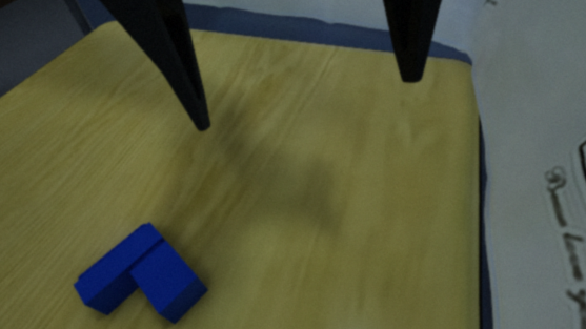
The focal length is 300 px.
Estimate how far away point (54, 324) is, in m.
0.226
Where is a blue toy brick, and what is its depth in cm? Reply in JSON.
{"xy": [117, 286], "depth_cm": 21.6}
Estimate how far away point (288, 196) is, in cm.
27.2
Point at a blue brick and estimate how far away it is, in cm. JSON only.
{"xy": [174, 281], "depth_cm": 20.3}
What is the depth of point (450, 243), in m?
0.228
